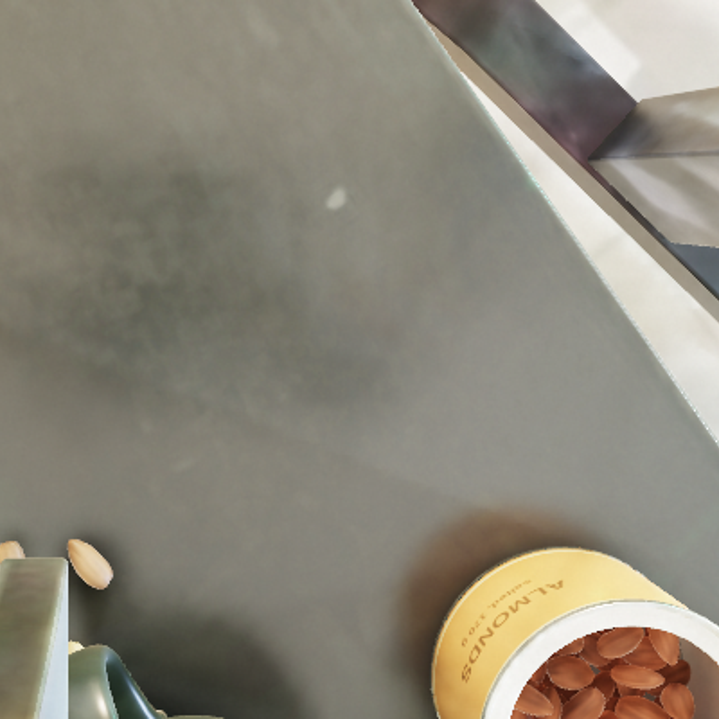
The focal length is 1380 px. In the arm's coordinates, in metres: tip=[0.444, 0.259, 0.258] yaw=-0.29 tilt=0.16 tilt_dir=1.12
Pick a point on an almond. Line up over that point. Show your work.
Almond: pixel (88, 567)
Going straight down, the gripper lands at: (232, 341)
Gap right in the image ≈ -0.044 m
Gap up in the image ≈ -0.072 m
Image right, in the arm's axes = (cos(yaw), sin(yaw)) = (cos(-0.29), sin(-0.29)) = (0.958, -0.286)
Image up, in the arm's axes = (-sin(yaw), cos(yaw)) = (0.286, 0.958)
Move = gap right × image right + gap up × image up = -0.044 × (0.958, -0.286) + (-0.072) × (0.286, 0.958) = (-0.063, -0.056) m
New position = tip + move = (0.444, 0.259) + (-0.063, -0.056) = (0.381, 0.203) m
Length of the move = √((-0.063)² + (-0.056)²) = 0.084 m
Lined up before the move (within 0.02 m)? 0.084 ≥ 0.02, so no
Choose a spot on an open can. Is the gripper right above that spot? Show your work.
Open can: pixel (502, 647)
Going straight down, the gripper lands at: (232, 341)
Gap right in the image ≈ 0.077 m
Gap up in the image ≈ -0.082 m
Image right, in the arm's axes = (cos(yaw), sin(yaw)) = (cos(-0.29), sin(-0.29)) = (0.958, -0.286)
Image up, in the arm's axes = (-sin(yaw), cos(yaw)) = (0.286, 0.958)
Move = gap right × image right + gap up × image up = 0.077 × (0.958, -0.286) + (-0.082) × (0.286, 0.958) = (0.050, -0.101) m
New position = tip + move = (0.444, 0.259) + (0.050, -0.101) = (0.494, 0.158) m
Length of the move = √(0.050² + (-0.101)²) = 0.113 m
Lined up (within 0.02 m)? 0.113 ≥ 0.02, so no
